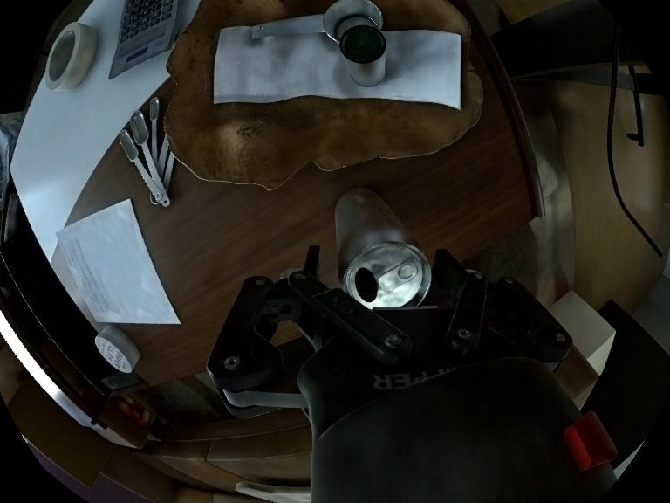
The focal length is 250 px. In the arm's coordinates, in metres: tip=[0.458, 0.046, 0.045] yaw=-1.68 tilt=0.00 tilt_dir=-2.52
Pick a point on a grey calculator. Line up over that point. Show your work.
Grey calculator: at (159, 31)
Going straight down, the gripper lands at: (359, 211)
Gap right in the image ≈ -0.242 m
Gap up in the image ≈ 0.234 m
Image right, in the arm's axes = (cos(yaw), sin(yaw)) = (cos(-1.68), sin(-1.68)) = (-0.109, -0.994)
Image up, in the arm's axes = (-sin(yaw), cos(yaw)) = (0.994, -0.109)
Move = gap right × image right + gap up × image up = -0.242 × (-0.109, -0.994) + 0.234 × (0.994, -0.109) = (0.259, 0.215) m
Goal = tip + move = (0.458, 0.046) + (0.259, 0.215) = (0.717, 0.261) m
Length of the move = √(0.259² + 0.215²) = 0.337 m
Already lined up (within 0.02 m)? 0.337 ≥ 0.02, so no
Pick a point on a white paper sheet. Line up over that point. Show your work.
White paper sheet: at (119, 280)
Going straight down, the gripper lands at: (359, 211)
Gap right in the image ≈ -0.392 m
Gap up in the image ≈ -0.117 m
Image right, in the arm's axes = (cos(yaw), sin(yaw)) = (cos(-1.68), sin(-1.68)) = (-0.109, -0.994)
Image up, in the arm's axes = (-sin(yaw), cos(yaw)) = (0.994, -0.109)
Move = gap right × image right + gap up × image up = -0.392 × (-0.109, -0.994) + (-0.117) × (0.994, -0.109) = (-0.074, 0.402) m
Goal = tip + move = (0.458, 0.046) + (-0.074, 0.402) = (0.384, 0.448) m
Length of the move = √((-0.074)² + 0.402²) = 0.409 m
Already lined up (within 0.02 m)? 0.409 ≥ 0.02, so no
